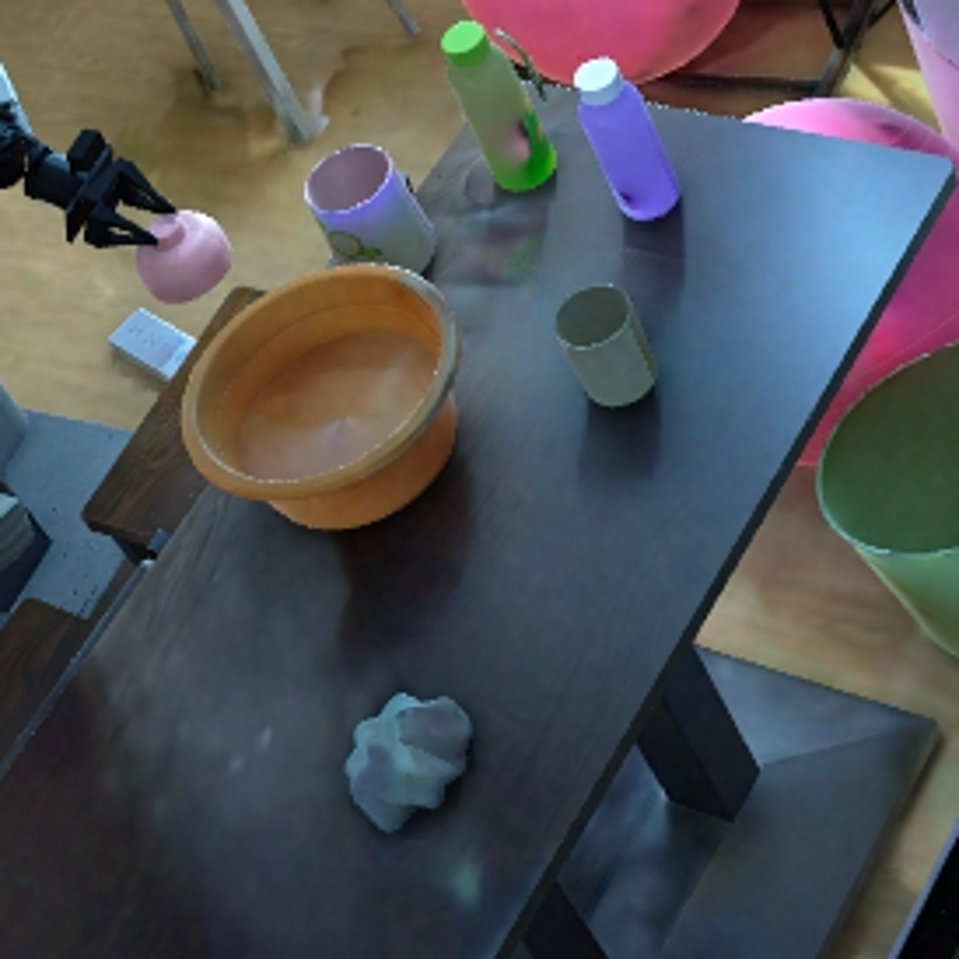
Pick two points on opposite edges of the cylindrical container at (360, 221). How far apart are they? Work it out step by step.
Real size ≈ 10.4 cm
Opposite edges: (326, 239), (412, 196)
Apparent size = √((412 − 326)² + (239 − 196)²) = 96 px
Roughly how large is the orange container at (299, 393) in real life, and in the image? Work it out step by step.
Real size ≈ 27.5 cm
Opposite edges: (322, 269), (322, 527)
Apparent size = 527 − 269 = 258 px
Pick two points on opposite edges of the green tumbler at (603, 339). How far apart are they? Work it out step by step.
Real size ≈ 12.4 cm
Opposite edges: (579, 290), (635, 402)
Apparent size = √((635 − 579)² + (402 − 290)²) = 125 px
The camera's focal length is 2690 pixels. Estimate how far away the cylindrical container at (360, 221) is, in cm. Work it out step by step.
Distance from the camera = focal length × real size / apparent size = 2690 × 10.4 / 96 = 291.4 cm
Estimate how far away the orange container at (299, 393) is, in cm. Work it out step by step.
Distance from the camera = focal length × real size / apparent size = 2690 × 27.5 / 258 = 286.7 cm
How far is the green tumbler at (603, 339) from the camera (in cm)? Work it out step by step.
Distance from the camera = focal length × real size / apparent size = 2690 × 12.4 / 125 = 266.8 cm
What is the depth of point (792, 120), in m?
3.34
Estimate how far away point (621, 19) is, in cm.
389.4
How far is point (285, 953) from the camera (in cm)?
239.2
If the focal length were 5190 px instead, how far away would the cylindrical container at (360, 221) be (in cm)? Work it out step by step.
Distance from the camera = focal length × real size / apparent size = 5190 × 10.4 / 96 = 562.2 cm
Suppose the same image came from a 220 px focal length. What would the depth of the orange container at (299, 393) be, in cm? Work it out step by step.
Distance from the camera = focal length × real size / apparent size = 220 × 27.5 / 258 = 23.4 cm
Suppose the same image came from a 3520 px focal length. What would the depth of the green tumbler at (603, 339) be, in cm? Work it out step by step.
Distance from the camera = focal length × real size / apparent size = 3520 × 12.4 / 125 = 349.2 cm
